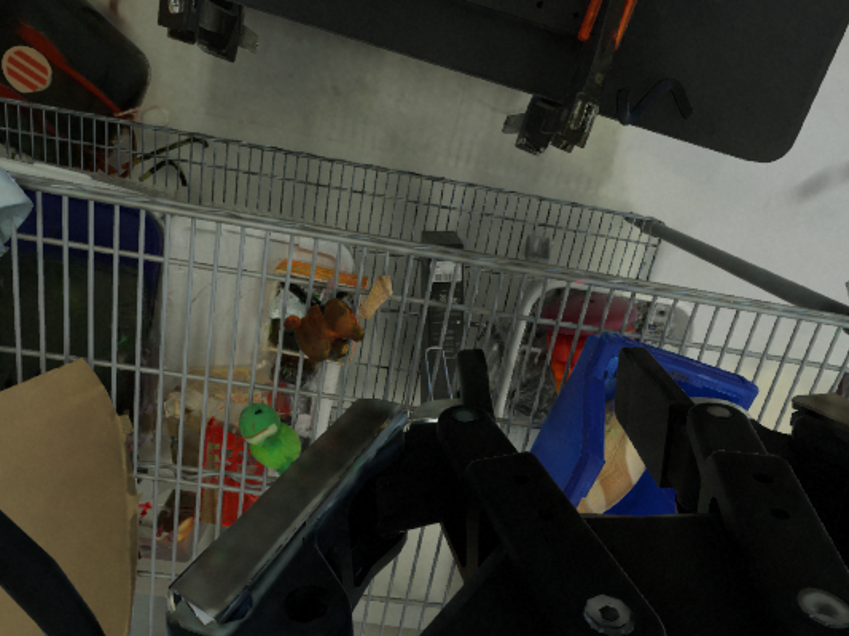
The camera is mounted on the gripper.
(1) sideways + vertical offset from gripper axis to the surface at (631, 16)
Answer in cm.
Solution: Right: 10.1 centimetres; up: 13.2 centimetres
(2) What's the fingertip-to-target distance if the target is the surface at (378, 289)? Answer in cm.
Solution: Roughly 34.4 centimetres
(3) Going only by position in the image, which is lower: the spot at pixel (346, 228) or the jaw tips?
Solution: The jaw tips
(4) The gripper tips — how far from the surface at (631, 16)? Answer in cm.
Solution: Roughly 33.8 centimetres
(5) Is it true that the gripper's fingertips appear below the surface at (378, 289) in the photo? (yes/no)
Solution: Yes
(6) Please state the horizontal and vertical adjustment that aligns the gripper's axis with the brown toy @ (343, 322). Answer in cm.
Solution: Left: 10.6 centimetres; down: 9.3 centimetres
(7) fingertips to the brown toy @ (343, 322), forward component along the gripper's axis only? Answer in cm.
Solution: Roughly 30.3 centimetres
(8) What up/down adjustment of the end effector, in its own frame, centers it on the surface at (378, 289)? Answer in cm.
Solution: Down: 7.2 centimetres
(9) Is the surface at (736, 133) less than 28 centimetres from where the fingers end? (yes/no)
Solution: No
